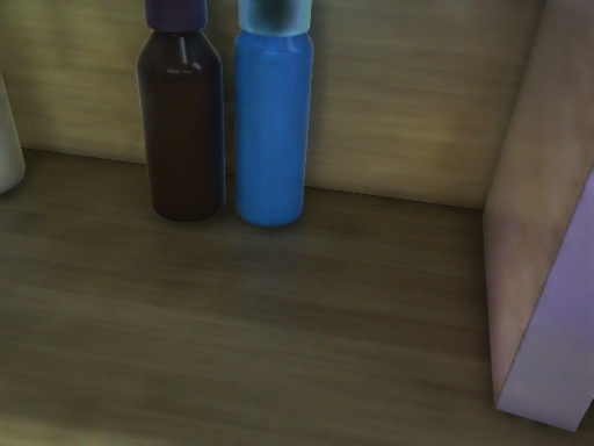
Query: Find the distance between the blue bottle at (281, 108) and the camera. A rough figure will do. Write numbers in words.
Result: twenty-eight centimetres
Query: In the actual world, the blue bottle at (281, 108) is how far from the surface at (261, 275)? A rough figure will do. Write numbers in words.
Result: eight centimetres
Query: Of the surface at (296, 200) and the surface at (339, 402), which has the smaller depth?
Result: the surface at (339, 402)
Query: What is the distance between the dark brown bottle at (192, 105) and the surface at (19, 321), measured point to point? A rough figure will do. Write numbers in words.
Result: thirteen centimetres
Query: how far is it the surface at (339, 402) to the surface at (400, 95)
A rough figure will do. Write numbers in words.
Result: eighteen centimetres
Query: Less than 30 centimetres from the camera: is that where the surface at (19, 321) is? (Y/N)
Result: Y
